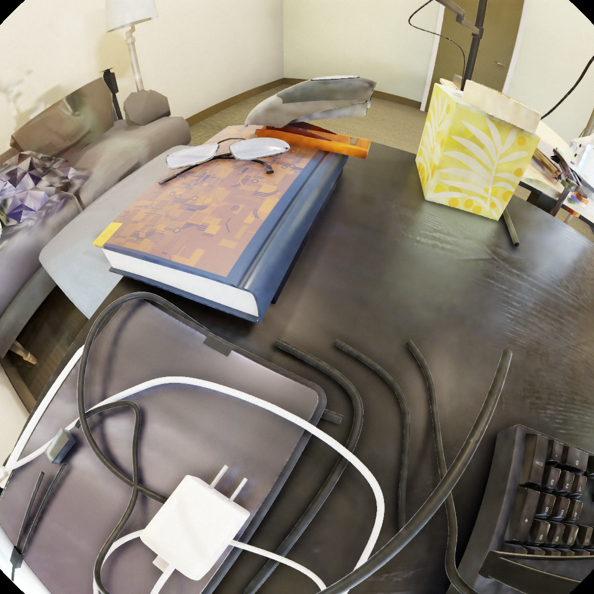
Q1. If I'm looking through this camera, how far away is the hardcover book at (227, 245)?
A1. 17.9 cm.

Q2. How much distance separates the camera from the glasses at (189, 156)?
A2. 23.3 cm.

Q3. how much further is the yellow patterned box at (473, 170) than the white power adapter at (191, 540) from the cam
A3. 16.1 cm.

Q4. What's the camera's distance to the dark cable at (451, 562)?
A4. 6.7 cm.

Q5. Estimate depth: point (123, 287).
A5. 22.2 cm.

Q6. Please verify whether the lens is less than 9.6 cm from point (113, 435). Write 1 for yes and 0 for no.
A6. 0

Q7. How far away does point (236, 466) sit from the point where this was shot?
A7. 13.4 cm.

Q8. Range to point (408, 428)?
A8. 15.4 cm.

